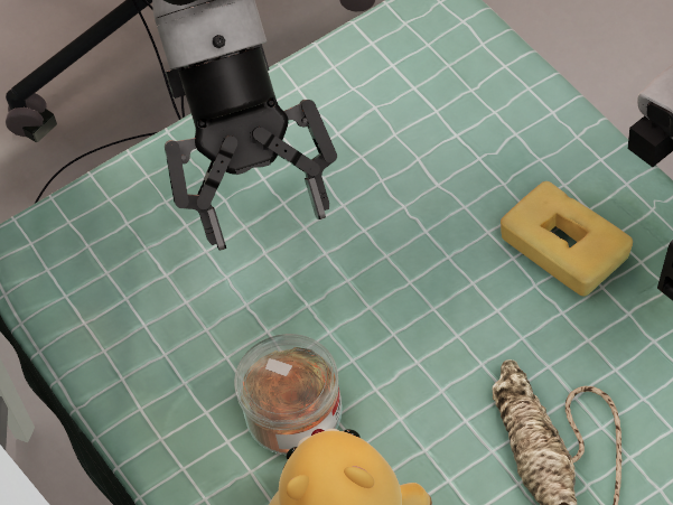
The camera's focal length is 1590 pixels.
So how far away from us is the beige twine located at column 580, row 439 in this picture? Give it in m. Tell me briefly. 1.39m from the camera.
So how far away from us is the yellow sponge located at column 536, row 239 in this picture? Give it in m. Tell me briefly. 1.49m from the camera.
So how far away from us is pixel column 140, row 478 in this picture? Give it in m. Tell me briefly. 1.42m from the camera.
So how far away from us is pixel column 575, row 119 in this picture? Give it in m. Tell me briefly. 1.60m from the camera.
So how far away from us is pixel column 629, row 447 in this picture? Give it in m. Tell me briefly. 1.39m from the camera.
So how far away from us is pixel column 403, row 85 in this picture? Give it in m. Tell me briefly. 1.65m from the camera.
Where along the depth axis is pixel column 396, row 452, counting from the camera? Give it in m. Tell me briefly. 1.41m from the camera.
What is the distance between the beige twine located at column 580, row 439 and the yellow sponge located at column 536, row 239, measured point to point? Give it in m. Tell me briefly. Looks like 0.20m.
